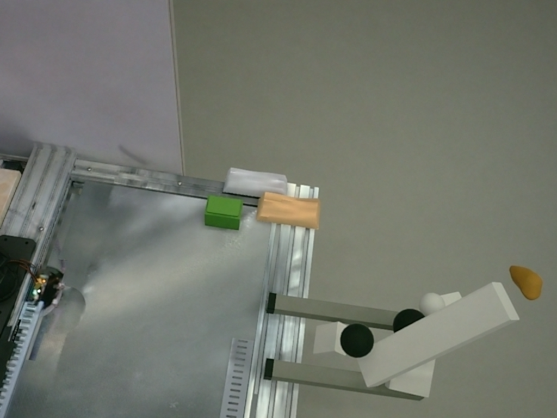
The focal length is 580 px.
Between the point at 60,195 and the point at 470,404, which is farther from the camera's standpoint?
the point at 470,404

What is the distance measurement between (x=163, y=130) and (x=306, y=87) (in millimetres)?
1349

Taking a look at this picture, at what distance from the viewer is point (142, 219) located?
1.175 metres

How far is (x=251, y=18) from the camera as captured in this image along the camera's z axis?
8.381ft

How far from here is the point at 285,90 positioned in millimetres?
2369

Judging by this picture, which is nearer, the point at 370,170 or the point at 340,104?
the point at 370,170

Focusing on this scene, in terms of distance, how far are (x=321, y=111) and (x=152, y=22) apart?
149.1 centimetres

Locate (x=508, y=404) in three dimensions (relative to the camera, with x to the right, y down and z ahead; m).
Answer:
(0.717, 0.608, 1.820)

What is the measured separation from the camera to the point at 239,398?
1.020 meters

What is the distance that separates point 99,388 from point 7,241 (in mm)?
337

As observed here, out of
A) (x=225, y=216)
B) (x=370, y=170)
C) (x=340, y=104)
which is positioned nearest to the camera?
(x=225, y=216)

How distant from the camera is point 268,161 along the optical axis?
2.189 m

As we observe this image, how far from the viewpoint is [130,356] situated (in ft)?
3.405

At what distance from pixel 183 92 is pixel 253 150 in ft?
1.257

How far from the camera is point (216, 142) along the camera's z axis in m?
2.210

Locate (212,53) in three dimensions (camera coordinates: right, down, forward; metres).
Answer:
(-0.272, -0.646, 2.432)

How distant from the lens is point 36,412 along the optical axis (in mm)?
977

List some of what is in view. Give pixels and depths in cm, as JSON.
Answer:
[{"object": "tan packet", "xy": [290, 210], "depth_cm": 118.2}, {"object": "green box", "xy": [233, 209], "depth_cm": 114.5}, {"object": "white packet", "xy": [253, 182], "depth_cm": 120.0}]
